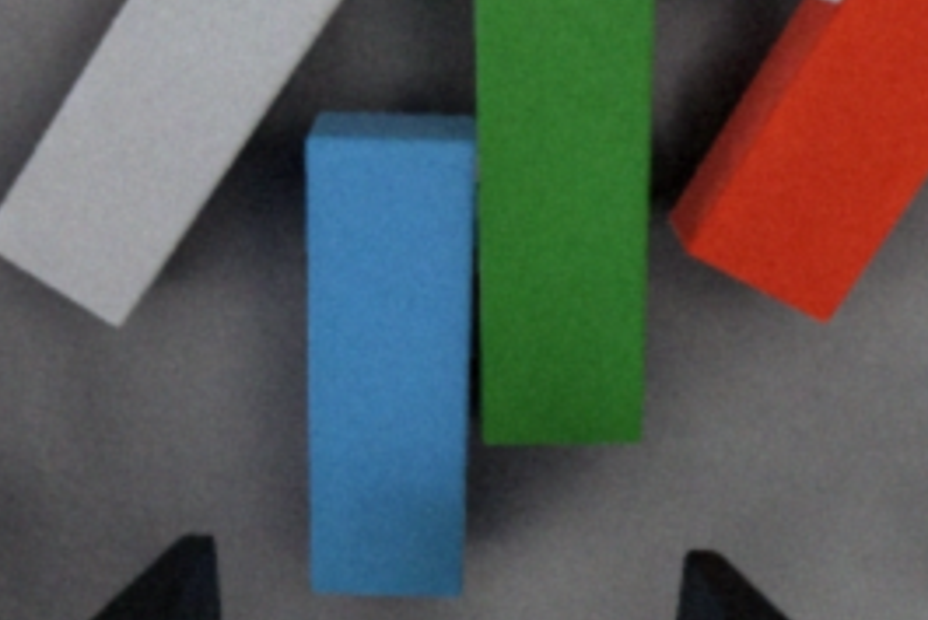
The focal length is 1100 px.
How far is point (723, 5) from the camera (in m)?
0.110
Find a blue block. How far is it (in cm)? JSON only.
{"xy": [400, 190], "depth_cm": 10.6}
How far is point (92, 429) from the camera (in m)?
0.125
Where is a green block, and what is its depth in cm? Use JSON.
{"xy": [541, 103], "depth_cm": 10.3}
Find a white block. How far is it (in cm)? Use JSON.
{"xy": [197, 8], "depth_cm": 10.2}
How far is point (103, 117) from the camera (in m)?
0.105
